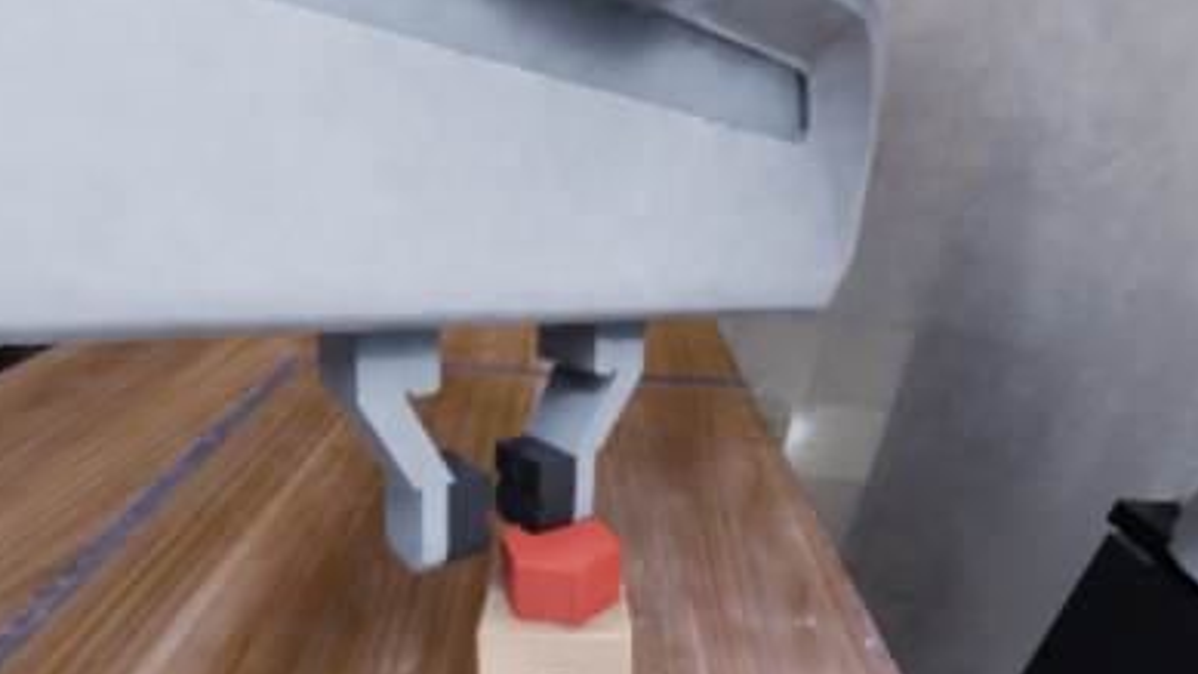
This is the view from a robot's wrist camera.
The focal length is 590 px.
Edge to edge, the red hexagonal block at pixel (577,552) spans 2.4 centimeters.
